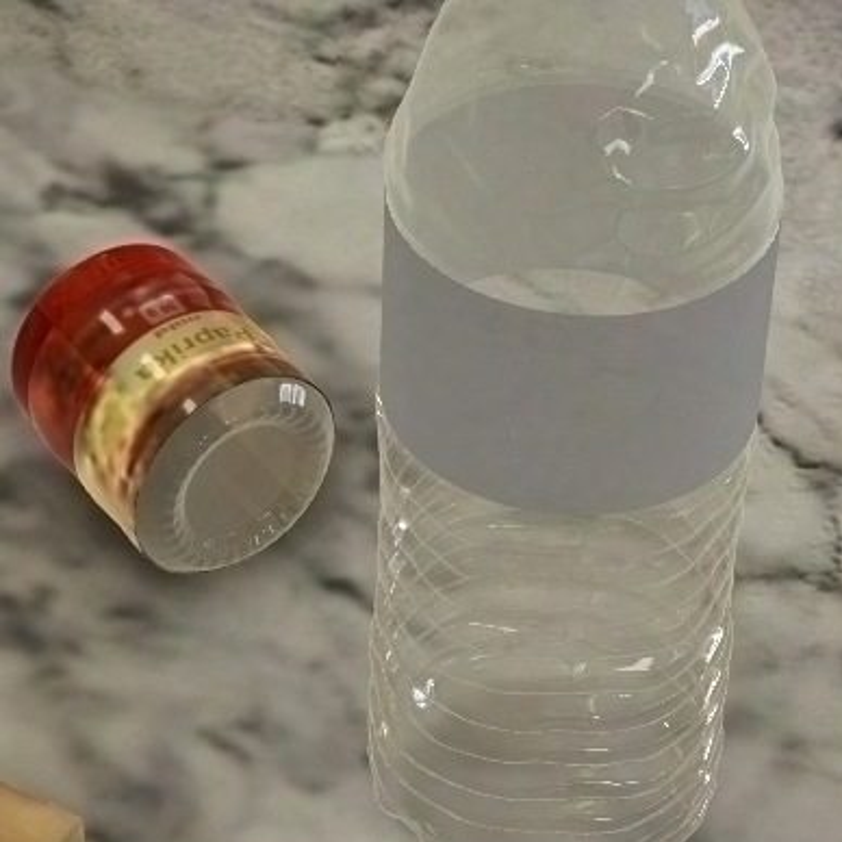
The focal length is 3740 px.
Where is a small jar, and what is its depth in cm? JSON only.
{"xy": [198, 389], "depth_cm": 69.2}
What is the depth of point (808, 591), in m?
0.726
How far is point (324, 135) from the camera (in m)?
0.826
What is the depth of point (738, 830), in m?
0.679
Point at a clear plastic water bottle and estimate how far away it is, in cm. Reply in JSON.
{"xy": [524, 376], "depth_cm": 57.9}
